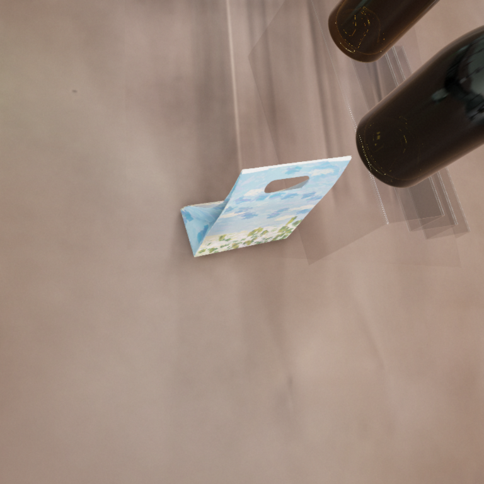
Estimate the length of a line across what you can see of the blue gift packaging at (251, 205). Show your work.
True span ~ 16.1 cm
Endpoints: (183, 220), (328, 190)
Span in the image = sqrt((328 - 183)**2 + (220 - 190)**2) = 148 px
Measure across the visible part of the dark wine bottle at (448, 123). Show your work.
True span ~ 8.4 cm
Endpoints: (408, 77), (472, 151)
Span in the image = sqrt((472 - 408)**2 + (151 - 77)**2) = 98 px
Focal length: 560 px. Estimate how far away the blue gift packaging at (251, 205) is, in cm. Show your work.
Depth = focal length * true span / span in the image = 560 * 16.1 / 148 = 60.9 cm
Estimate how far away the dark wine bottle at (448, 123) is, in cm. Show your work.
Depth = focal length * true span / span in the image = 560 * 8.4 / 98 = 48.0 cm
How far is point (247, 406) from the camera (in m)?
0.59
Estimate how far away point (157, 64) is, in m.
0.67
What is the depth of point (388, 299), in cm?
70.3
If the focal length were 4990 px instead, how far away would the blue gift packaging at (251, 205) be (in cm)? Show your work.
Depth = focal length * true span / span in the image = 4990 * 16.1 / 148 = 542.8 cm
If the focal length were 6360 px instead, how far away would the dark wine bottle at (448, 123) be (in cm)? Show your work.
Depth = focal length * true span / span in the image = 6360 * 8.4 / 98 = 545.1 cm
